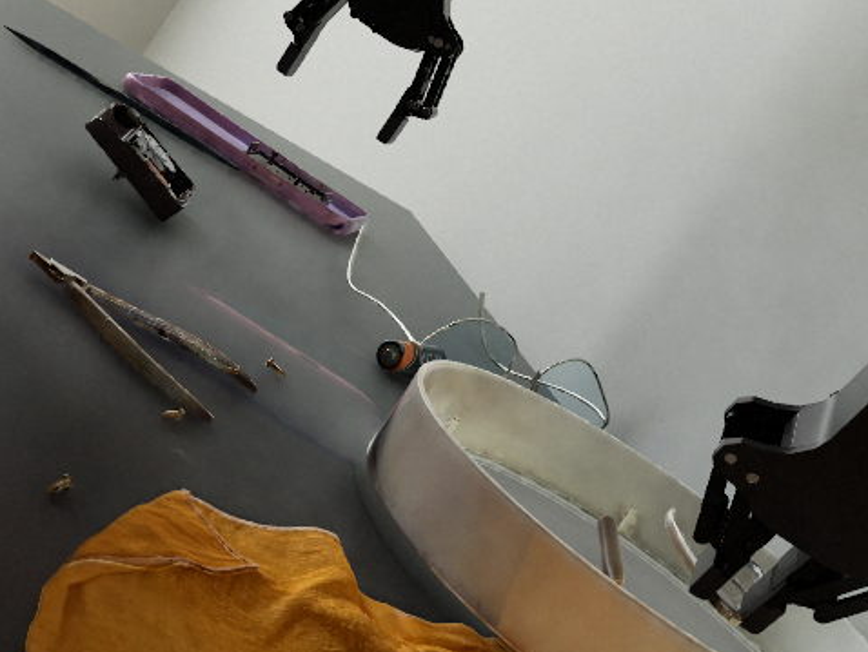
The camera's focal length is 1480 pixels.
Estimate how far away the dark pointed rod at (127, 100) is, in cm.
79.9
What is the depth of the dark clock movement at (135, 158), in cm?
65.3
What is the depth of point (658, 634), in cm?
44.4
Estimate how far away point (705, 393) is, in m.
0.785
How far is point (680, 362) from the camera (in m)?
0.815
